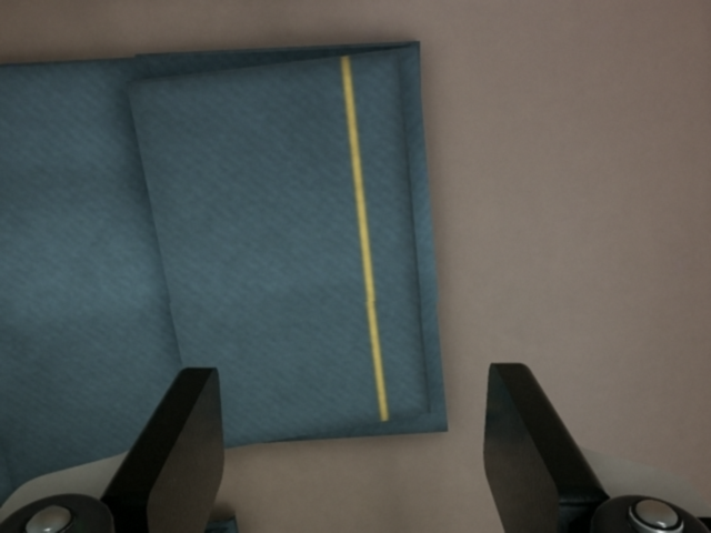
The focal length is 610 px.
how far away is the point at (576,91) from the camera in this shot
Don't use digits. Nineteen centimetres
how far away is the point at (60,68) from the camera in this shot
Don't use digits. Nineteen centimetres
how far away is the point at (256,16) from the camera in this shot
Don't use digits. Nineteen centimetres
